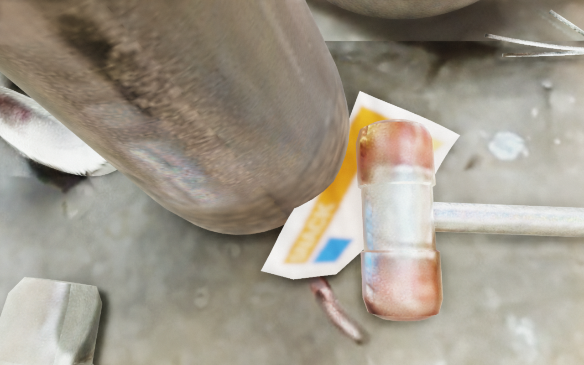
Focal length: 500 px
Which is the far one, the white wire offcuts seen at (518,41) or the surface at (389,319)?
the white wire offcuts seen at (518,41)
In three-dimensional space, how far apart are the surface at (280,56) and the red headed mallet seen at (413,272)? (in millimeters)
111 millimetres
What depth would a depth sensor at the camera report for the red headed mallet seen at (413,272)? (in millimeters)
206 millimetres
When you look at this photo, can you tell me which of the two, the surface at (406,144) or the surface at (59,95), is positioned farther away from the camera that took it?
the surface at (406,144)
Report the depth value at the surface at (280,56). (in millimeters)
141 millimetres
